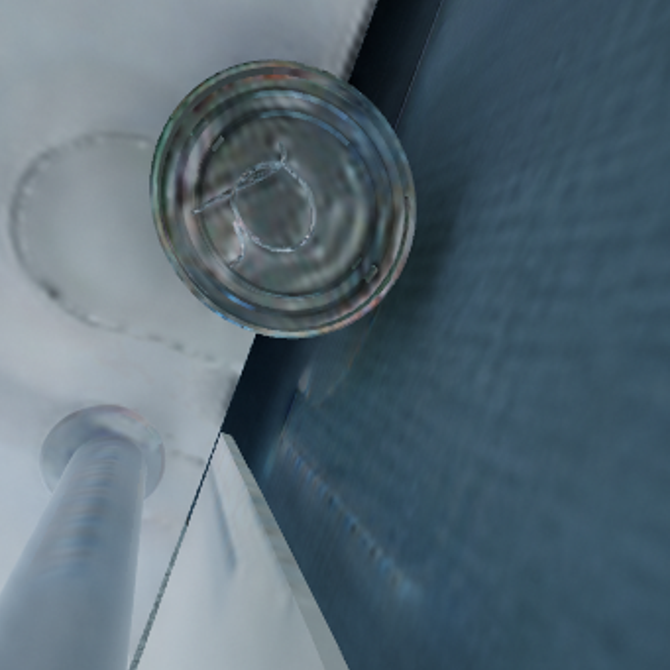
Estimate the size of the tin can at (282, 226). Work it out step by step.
Physical size ≈ 6.5 cm
Edges: (282, 61), (282, 337)
Size in pixels = 337 − 61 = 276 px
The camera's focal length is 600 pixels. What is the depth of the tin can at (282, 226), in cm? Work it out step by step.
Depth = focal length × physical size / size in pixels = 600 × 6.5 / 276 = 14.1 cm
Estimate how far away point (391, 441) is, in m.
0.159
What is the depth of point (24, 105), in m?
0.187
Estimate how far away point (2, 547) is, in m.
0.206
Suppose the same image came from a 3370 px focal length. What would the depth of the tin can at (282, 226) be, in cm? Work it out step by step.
Depth = focal length × physical size / size in pixels = 3370 × 6.5 / 276 = 79.4 cm
